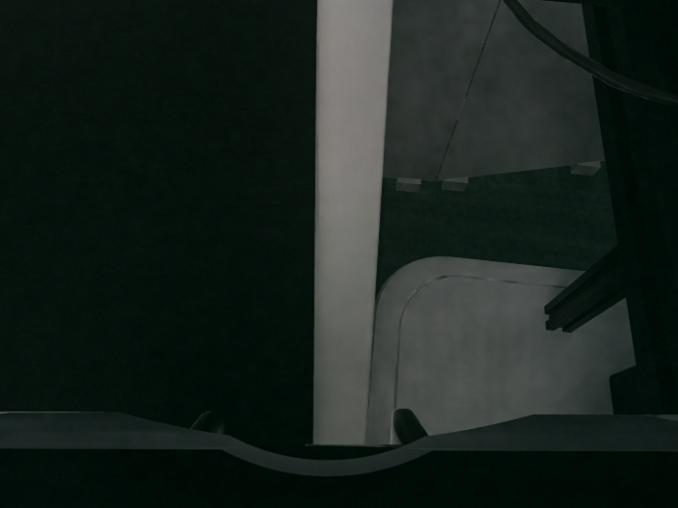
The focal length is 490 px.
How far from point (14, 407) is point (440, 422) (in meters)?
0.461

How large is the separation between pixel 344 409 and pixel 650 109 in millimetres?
169

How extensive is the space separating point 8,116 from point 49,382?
11.6 centimetres

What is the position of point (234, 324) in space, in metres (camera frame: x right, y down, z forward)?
(-0.035, 0.023, 0.163)

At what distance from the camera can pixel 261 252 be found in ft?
0.574

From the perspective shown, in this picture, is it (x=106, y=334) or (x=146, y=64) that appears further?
(x=146, y=64)

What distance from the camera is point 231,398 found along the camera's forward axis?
15.3 cm

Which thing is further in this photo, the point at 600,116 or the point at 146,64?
the point at 600,116

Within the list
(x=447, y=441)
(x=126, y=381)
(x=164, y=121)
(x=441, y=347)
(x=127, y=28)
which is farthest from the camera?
(x=441, y=347)

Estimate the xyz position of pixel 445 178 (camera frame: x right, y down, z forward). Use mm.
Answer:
(227, -161, 1058)

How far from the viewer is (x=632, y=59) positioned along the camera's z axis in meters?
0.212

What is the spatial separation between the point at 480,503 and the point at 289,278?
0.156 meters

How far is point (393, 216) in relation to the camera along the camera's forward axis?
3.461ft

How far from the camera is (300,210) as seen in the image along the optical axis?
0.182 metres

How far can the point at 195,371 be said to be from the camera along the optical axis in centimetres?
15.6

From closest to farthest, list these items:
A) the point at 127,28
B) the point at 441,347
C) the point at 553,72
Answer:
the point at 127,28 → the point at 441,347 → the point at 553,72

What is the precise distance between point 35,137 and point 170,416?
0.127 meters

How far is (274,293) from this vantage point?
6.62 inches

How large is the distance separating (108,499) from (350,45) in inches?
9.13

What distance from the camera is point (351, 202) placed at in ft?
0.615

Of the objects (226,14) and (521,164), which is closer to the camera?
(226,14)

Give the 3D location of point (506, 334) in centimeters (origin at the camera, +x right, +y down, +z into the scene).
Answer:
(19.8, 9.4, 58.3)

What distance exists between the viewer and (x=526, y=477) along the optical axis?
0.017m
